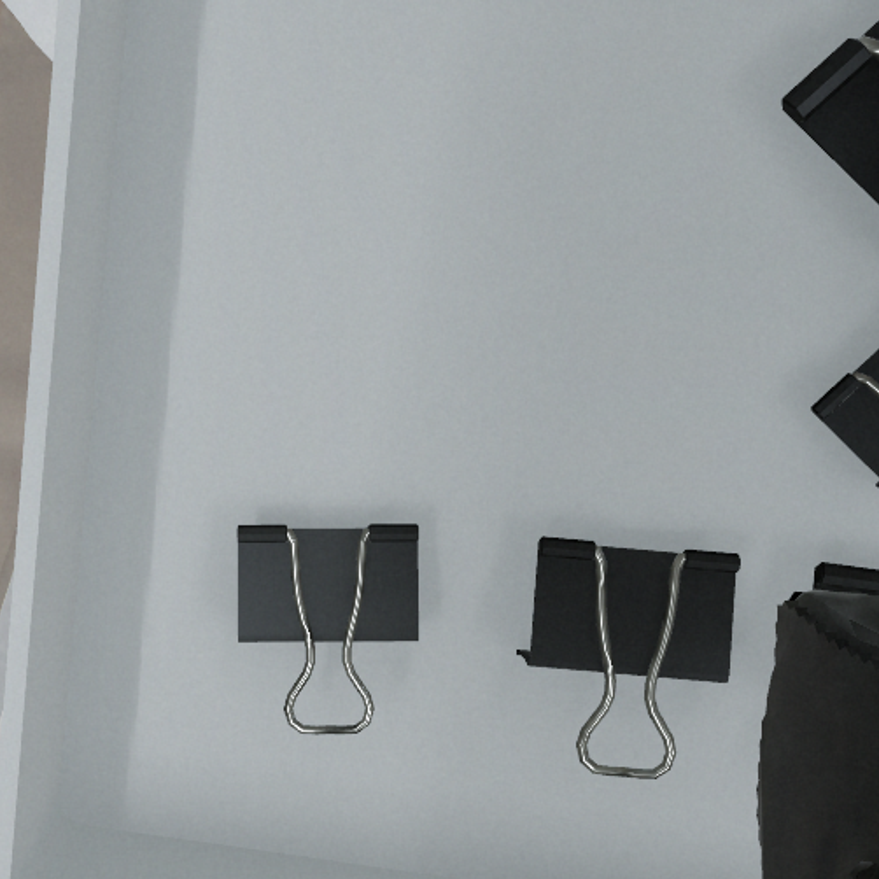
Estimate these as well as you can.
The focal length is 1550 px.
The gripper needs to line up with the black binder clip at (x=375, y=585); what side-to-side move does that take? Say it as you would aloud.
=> nine millimetres to the right
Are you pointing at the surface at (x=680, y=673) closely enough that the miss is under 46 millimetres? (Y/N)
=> N
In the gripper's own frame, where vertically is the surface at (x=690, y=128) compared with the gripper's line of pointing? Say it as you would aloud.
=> eight millimetres up
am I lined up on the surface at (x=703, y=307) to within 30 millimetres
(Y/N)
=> N
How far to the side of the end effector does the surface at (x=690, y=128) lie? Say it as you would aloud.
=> forty-one millimetres to the right
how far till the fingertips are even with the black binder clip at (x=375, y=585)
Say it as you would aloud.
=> seventy-nine millimetres
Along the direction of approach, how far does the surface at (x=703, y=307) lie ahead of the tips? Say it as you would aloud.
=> ninety millimetres
